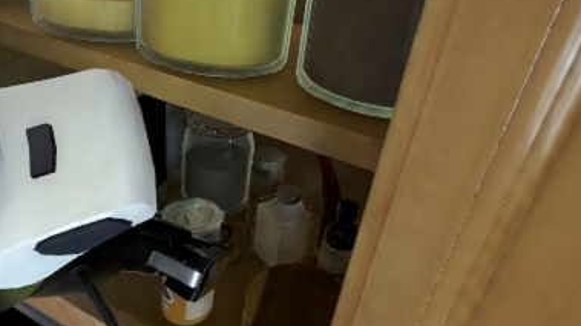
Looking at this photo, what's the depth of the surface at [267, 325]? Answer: 32 centimetres
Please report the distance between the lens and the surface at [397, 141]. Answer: 16 centimetres
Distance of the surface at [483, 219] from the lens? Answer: 15 centimetres
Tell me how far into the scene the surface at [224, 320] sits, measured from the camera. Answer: 39 centimetres
